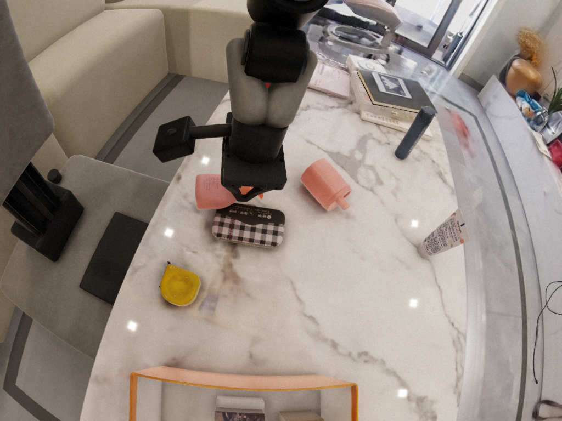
Prompt: Where along the depth axis is the black notebook at pixel [412, 90], counting from the camera? (in inches)
Response: around 23.1 in

Prompt: Check if the green spiky plant at pixel [557, 107] is closer to camera than the salmon pink cylinder at pixel [332, 192]. Return a boolean.
Response: false

Prompt: Estimate the distance from the camera to the point at [303, 323]. (in inches)
Response: around 13.0 in

